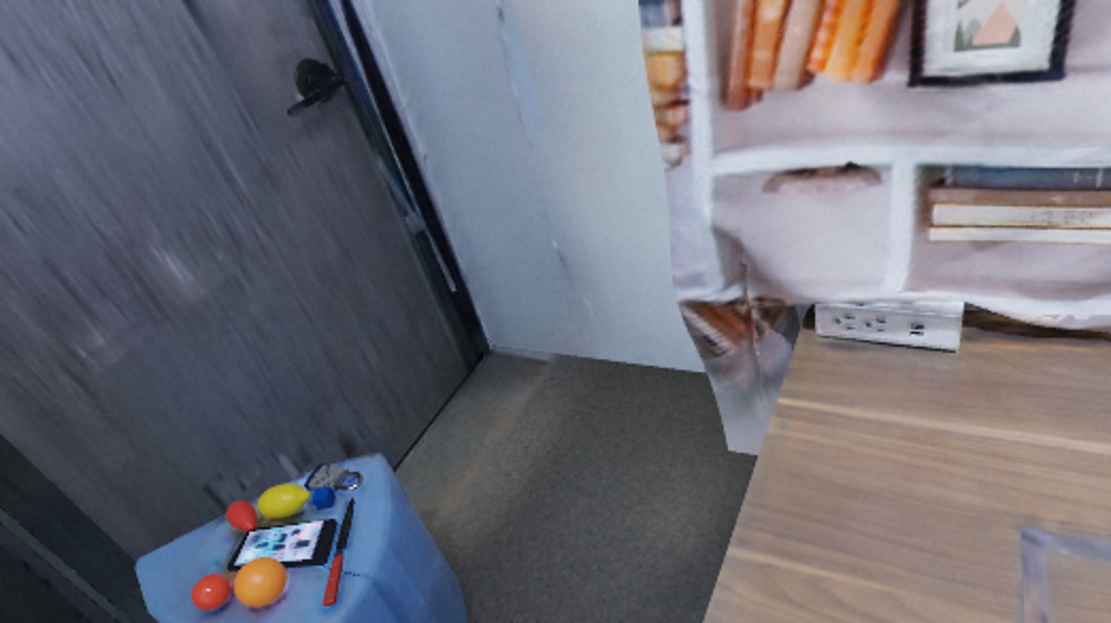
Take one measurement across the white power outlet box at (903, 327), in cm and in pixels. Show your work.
Actual size ~ 14.0 cm
Endpoints: (815, 327), (962, 327)
Size in pixels = 962 - 815 = 147 px
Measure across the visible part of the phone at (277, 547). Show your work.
Actual size ~ 17.8 cm
Endpoints: (234, 553), (334, 541)
Size in pixels = sqrt((334 - 234)**2 + (553 - 541)**2) = 101 px
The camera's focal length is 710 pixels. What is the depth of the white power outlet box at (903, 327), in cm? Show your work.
Depth = focal length * actual size / size in pixels = 710 * 14.0 / 147 = 67.6 cm
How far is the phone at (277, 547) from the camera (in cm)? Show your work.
Depth = focal length * actual size / size in pixels = 710 * 17.8 / 101 = 125.1 cm
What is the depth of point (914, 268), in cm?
66.5
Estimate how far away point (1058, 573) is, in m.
0.504
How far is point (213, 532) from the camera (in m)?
1.251
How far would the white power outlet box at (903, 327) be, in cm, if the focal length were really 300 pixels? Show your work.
Depth = focal length * actual size / size in pixels = 300 * 14.0 / 147 = 28.6 cm
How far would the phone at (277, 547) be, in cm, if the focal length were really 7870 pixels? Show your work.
Depth = focal length * actual size / size in pixels = 7870 * 17.8 / 101 = 1387.0 cm
